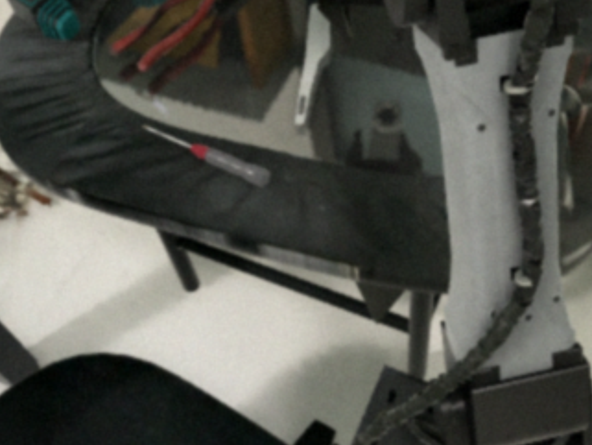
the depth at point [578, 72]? The picture puts point [578, 72] at a depth of 755 mm.
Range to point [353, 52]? Point [353, 52] is at a depth of 806 mm.
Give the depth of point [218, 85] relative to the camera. From the viewpoint of this photo, point [218, 85] is 800 mm away.
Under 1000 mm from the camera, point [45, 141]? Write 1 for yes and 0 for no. 1
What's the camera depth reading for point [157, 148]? Along the camera's viewing axis, point [157, 148] is 757 mm out.
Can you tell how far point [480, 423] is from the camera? The distance between the camera and point [480, 423] comes out to 444 mm.
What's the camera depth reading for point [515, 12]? Point [515, 12] appears at a camera distance of 357 mm.
